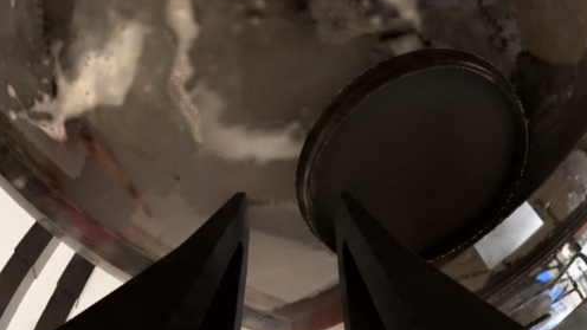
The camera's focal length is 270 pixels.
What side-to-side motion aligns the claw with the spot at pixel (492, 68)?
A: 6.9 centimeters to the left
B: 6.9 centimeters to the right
B: 6.9 centimeters to the right
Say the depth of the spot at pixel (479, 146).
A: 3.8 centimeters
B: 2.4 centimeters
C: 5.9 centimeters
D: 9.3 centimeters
D: 9.3 centimeters
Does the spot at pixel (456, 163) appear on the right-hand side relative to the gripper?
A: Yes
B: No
A: Yes
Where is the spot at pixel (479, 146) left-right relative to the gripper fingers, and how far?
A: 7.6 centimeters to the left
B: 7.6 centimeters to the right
B: 7.6 centimeters to the right
